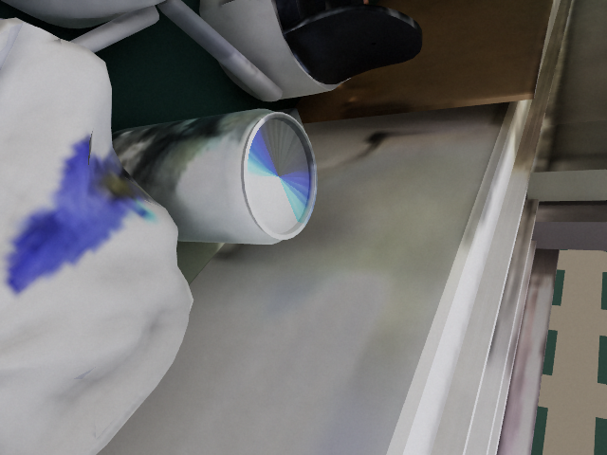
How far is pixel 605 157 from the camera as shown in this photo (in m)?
0.318

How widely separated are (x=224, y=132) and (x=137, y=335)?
93 millimetres

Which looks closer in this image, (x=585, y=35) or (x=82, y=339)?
(x=82, y=339)

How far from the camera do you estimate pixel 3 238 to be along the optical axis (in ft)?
0.525

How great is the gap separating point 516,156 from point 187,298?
25.6 centimetres

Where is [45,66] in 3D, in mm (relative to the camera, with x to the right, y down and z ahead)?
(-87, -55, 166)

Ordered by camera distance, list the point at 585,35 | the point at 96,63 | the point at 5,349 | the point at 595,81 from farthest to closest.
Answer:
the point at 585,35, the point at 595,81, the point at 96,63, the point at 5,349

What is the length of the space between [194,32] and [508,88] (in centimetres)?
20.9

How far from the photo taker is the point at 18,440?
161 mm

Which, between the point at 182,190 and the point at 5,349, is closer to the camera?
the point at 5,349

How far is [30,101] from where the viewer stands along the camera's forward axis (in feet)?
0.551

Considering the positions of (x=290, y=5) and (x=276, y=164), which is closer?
(x=276, y=164)

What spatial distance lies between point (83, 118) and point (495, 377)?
21.8 centimetres

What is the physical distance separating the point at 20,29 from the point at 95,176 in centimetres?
5.8

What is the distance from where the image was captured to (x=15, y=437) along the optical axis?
6.32 inches

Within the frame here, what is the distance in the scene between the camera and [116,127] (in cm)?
28.2

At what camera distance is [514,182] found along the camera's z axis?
0.327 meters

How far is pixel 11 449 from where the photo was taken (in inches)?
6.32

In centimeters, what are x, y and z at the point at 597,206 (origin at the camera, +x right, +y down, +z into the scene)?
(19.6, -1.4, 32.7)

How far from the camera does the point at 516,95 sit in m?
0.321

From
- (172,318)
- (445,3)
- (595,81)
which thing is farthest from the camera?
(445,3)

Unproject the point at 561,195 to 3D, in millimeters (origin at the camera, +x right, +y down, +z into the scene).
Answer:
(175, -22, 333)

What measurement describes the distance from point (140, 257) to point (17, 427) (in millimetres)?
72
